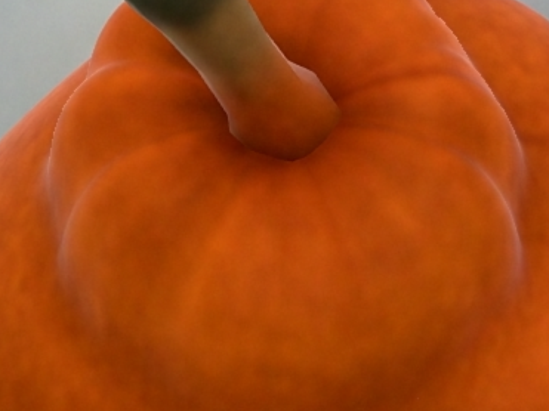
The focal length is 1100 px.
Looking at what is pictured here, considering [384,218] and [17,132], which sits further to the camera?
[17,132]

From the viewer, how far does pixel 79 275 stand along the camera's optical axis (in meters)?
0.082

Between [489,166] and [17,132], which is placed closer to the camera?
[489,166]

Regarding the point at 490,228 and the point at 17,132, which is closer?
the point at 490,228

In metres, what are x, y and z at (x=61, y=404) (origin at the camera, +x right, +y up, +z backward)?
(-0.017, -0.016, -0.086)

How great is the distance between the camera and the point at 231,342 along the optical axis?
0.074 metres

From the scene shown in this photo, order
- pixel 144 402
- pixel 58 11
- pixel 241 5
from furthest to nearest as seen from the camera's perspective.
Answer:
pixel 58 11 → pixel 144 402 → pixel 241 5

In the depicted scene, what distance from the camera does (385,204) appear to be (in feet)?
0.244

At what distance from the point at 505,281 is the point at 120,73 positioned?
1.25 inches

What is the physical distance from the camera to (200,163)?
7.4 cm

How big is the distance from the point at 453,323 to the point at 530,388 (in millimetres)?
12

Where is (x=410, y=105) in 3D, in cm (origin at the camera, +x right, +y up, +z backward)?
(0.9, 0.7, -7.7)

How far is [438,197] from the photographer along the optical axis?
0.075 meters

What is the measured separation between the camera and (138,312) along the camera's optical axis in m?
0.078

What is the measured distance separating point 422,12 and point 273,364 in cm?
2.9

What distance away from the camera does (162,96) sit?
76mm

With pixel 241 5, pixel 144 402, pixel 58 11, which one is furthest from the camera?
pixel 58 11

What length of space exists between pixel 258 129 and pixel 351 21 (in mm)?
12

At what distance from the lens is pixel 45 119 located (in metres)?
0.098

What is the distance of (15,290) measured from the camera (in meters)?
0.089

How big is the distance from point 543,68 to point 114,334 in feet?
0.145

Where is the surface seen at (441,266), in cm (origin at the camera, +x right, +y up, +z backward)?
(1.1, -0.4, -7.5)
